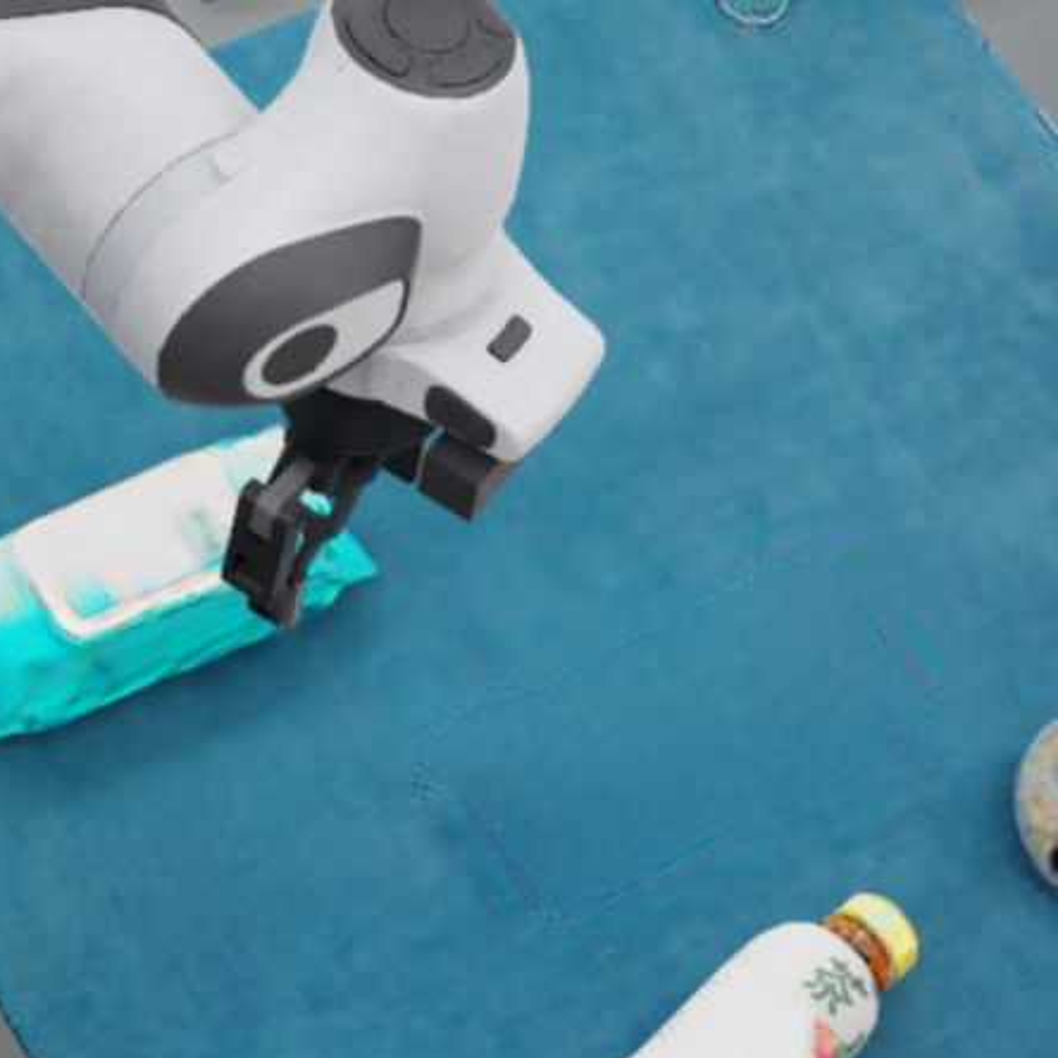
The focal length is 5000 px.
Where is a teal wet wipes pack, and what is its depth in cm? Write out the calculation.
Location: (55, 649)
Edges: (75, 503), (149, 683)
Apparent span = sqrt((149 - 75)^2 + (683 - 503)^2) = 195 px
True span ≈ 9.0 cm
Distance from the camera = focal length * true span / apparent span = 5000 * 9.0 / 195 = 230.8 cm
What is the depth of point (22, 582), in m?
2.284
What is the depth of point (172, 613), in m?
2.281
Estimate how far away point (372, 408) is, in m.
1.937
